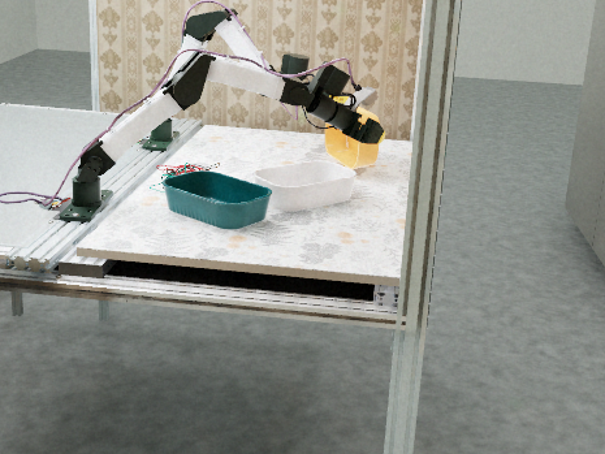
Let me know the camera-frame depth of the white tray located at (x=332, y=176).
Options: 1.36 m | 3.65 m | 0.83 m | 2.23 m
2.23 m

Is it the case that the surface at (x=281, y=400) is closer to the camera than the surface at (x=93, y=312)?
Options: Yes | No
Yes

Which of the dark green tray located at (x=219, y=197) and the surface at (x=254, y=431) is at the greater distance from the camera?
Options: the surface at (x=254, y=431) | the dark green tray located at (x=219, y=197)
the surface at (x=254, y=431)

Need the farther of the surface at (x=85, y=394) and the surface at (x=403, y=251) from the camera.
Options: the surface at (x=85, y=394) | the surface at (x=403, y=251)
the surface at (x=85, y=394)

